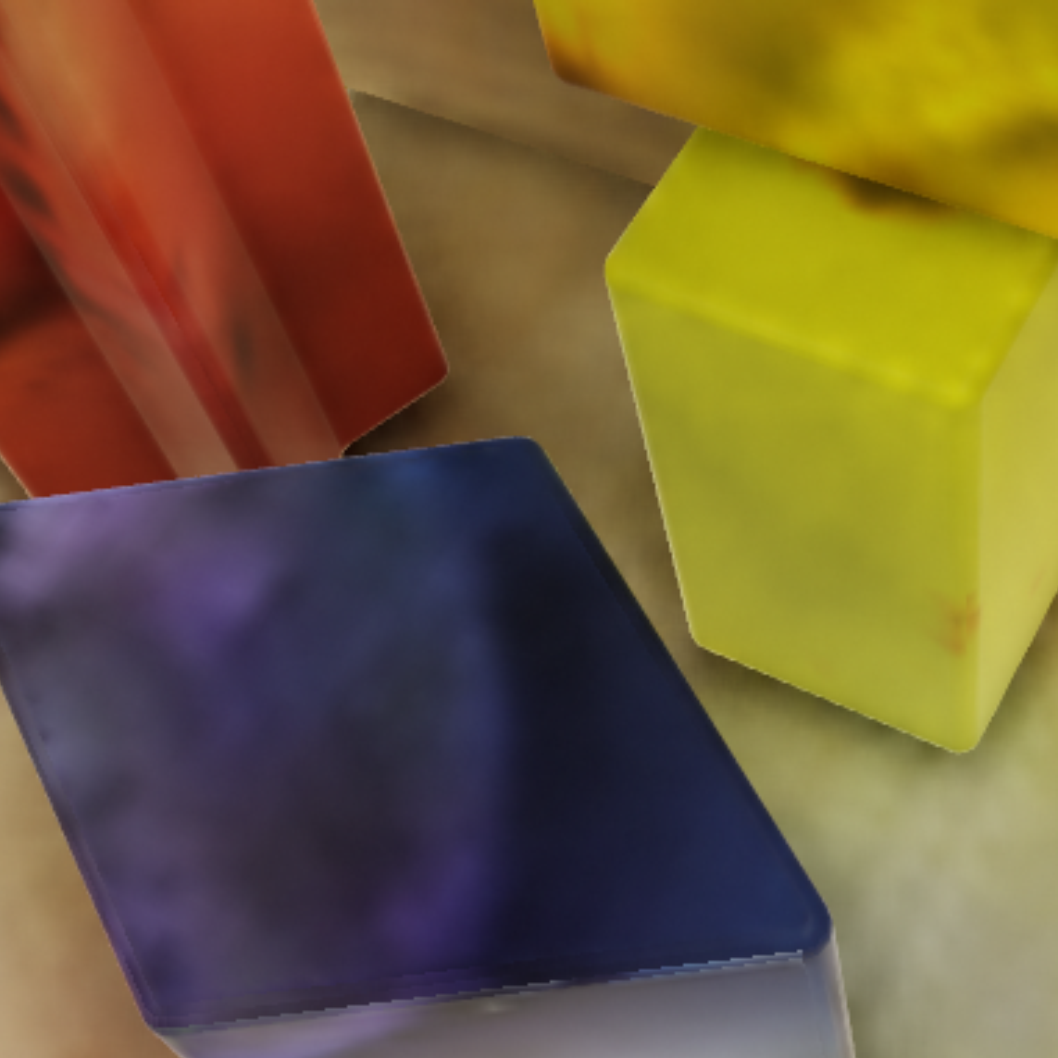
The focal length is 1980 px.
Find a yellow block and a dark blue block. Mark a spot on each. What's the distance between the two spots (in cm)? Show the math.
Yellow block: at (892, 376), depth ≈ 10.0 cm
Dark blue block: at (417, 851), depth ≈ 8.8 cm
Gap in the image plane ≈ 3.2 cm
Depth gap = 10.0 − 8.8 = 1.2 cm
Total distance = √(gap in the image plane² + depth gap²) = √(3.2² + 1.2²) = 3.4 cm
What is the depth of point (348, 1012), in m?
0.086
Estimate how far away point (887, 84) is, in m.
0.098
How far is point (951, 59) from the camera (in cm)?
9.5
